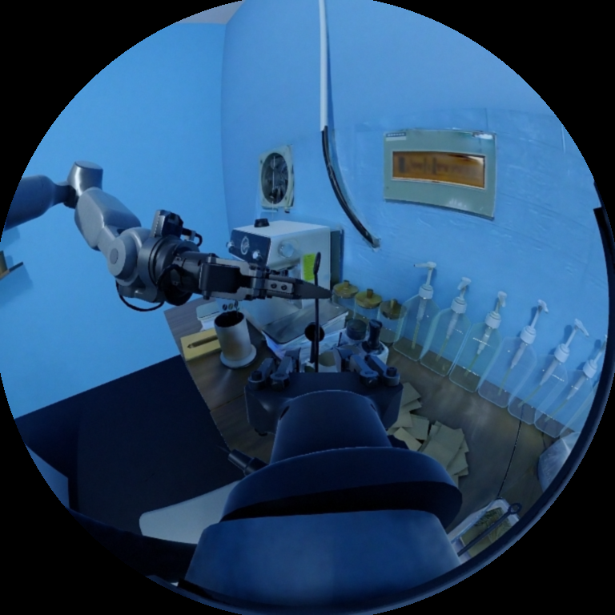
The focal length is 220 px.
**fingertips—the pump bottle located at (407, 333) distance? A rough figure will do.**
42cm

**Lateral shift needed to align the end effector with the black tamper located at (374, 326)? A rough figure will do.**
right: 15cm

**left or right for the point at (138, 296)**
left

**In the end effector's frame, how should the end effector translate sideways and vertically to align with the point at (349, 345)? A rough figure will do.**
right: 9cm, down: 8cm

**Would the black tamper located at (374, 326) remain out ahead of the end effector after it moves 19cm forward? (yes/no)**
yes

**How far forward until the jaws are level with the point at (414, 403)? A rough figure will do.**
18cm

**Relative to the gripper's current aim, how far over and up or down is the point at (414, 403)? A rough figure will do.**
right: 24cm, down: 20cm

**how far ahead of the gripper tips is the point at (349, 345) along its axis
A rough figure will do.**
30cm

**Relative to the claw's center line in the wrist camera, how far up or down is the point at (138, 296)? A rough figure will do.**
up: 6cm

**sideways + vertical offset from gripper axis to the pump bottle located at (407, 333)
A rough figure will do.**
right: 27cm, down: 6cm

